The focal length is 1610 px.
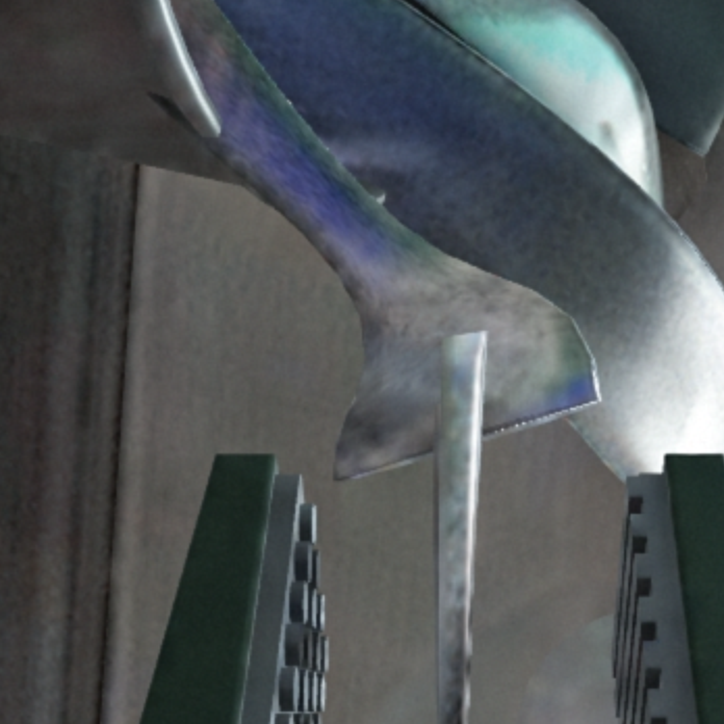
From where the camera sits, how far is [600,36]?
0.632 ft

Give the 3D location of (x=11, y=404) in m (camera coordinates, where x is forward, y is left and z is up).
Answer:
(0.290, 0.062, -0.008)

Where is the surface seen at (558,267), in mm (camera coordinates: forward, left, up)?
(179, -22, 11)

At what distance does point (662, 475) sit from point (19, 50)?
6.7cm

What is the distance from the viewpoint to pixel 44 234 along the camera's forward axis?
0.281 meters

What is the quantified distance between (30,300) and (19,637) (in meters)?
0.063

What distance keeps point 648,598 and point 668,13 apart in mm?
115

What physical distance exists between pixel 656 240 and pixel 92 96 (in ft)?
0.225

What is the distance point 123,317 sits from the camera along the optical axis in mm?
287

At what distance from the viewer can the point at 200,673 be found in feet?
0.356

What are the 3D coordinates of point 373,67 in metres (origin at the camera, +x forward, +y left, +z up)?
(0.177, -0.001, 0.032)

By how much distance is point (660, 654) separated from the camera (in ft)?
0.357

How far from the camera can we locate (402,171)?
17.7 cm

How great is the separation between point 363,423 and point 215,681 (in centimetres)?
3.0

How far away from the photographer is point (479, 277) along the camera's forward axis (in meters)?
0.137

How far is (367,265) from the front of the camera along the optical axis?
13.8 centimetres

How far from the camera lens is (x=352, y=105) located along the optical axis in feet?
0.578

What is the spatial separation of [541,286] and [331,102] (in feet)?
0.100
